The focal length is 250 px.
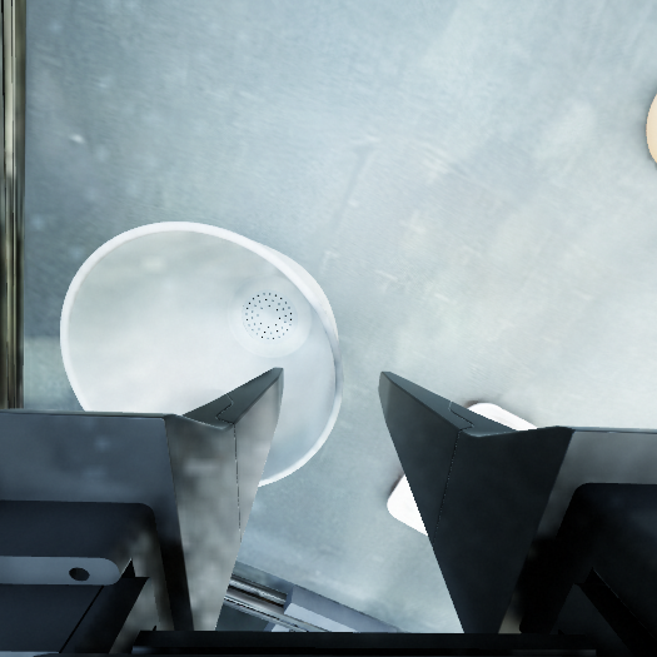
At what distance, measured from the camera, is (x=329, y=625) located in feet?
0.981

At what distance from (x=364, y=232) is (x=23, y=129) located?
0.274 metres

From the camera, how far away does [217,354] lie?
0.196 meters

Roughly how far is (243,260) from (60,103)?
183mm

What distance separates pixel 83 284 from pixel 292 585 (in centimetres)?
40.0

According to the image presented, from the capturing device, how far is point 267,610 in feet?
0.970

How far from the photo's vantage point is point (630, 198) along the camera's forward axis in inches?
6.85

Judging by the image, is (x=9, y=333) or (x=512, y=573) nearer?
(x=512, y=573)

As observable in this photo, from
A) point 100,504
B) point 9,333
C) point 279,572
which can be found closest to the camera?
point 100,504

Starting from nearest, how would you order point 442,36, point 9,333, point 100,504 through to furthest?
1. point 100,504
2. point 442,36
3. point 9,333

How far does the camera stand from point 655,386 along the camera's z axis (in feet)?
0.693

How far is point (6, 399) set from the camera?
0.777ft

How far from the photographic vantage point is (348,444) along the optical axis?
0.244 meters

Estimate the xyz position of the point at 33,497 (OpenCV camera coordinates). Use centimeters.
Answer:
(-4.4, 2.5, 3.5)

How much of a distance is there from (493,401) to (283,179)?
0.823 ft

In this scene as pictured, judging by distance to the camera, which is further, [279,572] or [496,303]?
[279,572]

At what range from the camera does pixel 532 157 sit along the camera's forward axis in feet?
0.556

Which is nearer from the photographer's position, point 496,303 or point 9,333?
point 496,303

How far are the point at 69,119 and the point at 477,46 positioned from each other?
0.288m

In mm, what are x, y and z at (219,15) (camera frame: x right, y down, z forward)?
(-72, -204, 154)

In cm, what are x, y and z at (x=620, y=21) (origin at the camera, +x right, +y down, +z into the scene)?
(16.9, -17.9, 14.8)

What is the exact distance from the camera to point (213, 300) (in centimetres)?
19.0

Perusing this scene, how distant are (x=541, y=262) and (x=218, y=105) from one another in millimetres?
259
